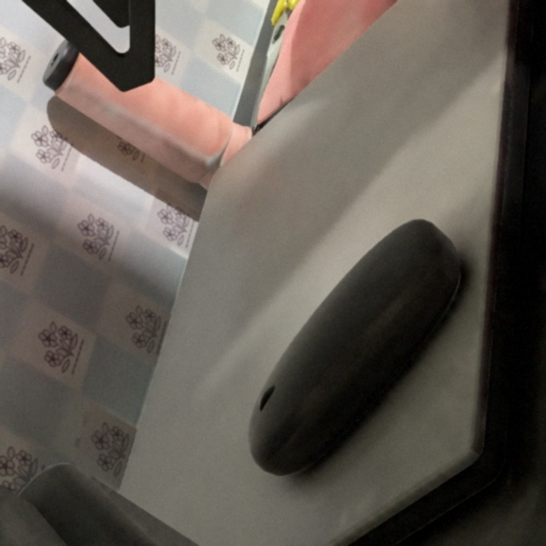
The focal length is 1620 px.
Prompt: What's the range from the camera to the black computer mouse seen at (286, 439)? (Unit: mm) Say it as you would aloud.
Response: Five hundred eighty-three millimetres

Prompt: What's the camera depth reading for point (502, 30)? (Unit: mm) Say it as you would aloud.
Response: Six hundred eighty-nine millimetres

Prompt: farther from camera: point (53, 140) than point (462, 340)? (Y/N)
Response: Y

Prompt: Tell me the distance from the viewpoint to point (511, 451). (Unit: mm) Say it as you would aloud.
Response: Five hundred twenty-nine millimetres

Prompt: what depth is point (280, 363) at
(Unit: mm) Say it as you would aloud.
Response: Six hundred fifteen millimetres

